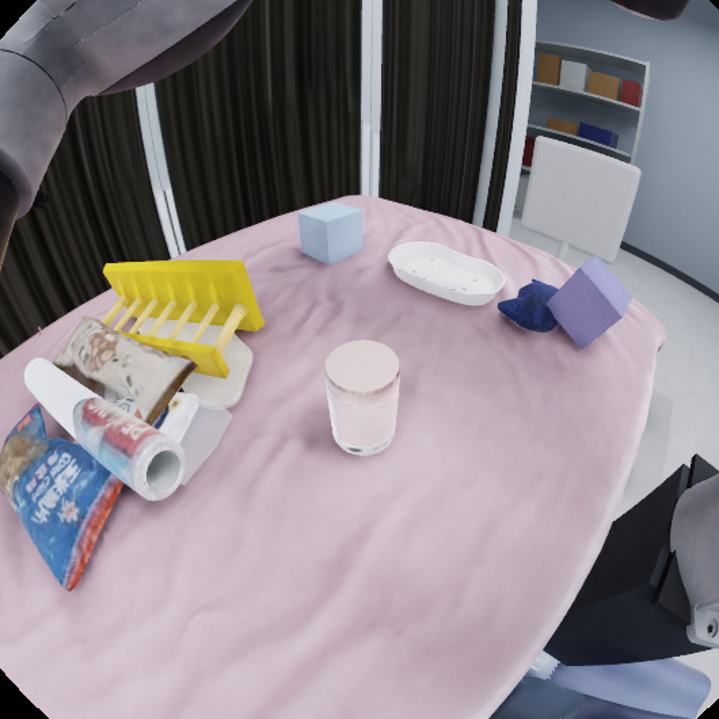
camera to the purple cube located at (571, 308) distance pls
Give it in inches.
12.7 inches
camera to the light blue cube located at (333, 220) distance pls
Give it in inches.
17.2 inches
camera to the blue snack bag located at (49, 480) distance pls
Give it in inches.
7.3 inches
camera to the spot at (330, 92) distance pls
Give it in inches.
28.9 inches
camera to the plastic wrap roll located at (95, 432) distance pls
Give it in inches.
7.4 inches
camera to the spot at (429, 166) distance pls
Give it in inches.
40.2 inches
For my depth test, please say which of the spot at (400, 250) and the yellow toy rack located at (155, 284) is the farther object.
the spot at (400, 250)
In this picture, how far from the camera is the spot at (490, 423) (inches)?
10.6 inches
